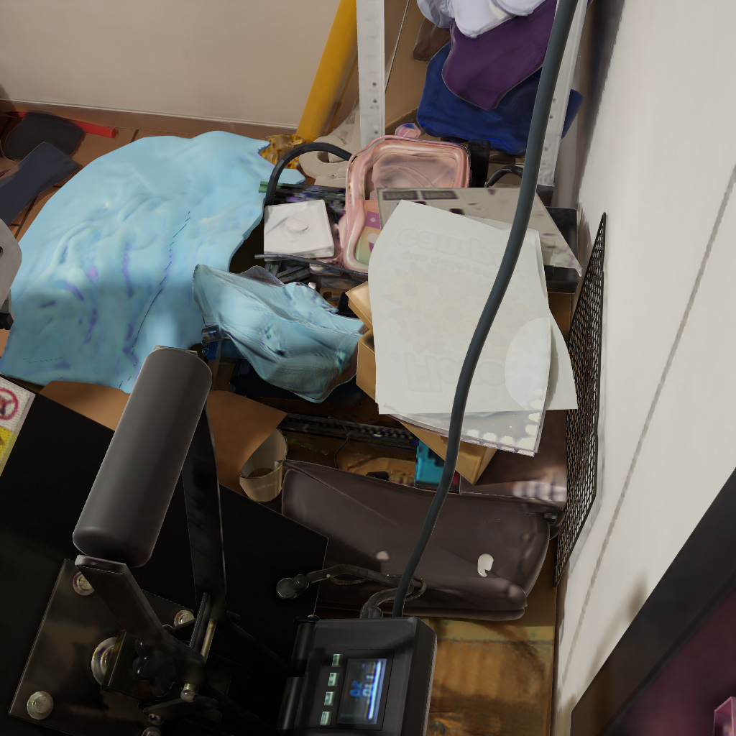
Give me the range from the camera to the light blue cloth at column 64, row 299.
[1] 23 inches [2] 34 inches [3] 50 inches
[3]
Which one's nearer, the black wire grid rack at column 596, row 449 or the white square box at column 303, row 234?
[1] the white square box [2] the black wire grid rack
[2]
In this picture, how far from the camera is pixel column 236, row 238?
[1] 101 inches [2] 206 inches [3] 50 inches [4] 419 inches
[3]
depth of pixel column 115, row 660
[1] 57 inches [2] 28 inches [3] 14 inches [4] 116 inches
[2]
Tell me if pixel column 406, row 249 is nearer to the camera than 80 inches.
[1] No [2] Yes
[2]
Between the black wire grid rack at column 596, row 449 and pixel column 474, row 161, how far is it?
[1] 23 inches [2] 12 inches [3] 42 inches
[1]
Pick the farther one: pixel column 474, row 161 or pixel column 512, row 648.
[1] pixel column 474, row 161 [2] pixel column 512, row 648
[1]
